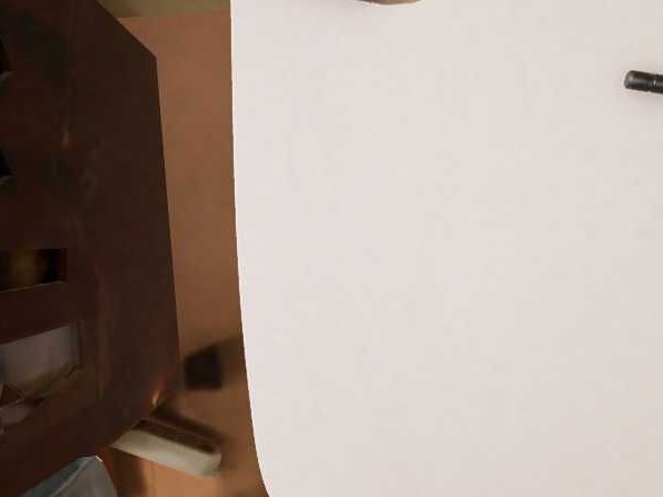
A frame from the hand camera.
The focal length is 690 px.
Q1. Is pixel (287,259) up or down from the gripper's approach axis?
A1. down

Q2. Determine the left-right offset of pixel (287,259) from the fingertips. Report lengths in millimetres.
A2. left: 66

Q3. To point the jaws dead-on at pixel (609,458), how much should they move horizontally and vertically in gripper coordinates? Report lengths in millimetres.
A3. right: 118 and down: 209

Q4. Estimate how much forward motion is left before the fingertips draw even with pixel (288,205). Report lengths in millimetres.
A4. 291

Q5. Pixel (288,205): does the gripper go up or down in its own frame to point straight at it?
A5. down

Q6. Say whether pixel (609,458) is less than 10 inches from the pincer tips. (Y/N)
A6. N

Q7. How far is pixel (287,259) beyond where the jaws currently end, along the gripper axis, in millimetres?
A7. 277

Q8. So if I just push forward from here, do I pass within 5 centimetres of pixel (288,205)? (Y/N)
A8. N

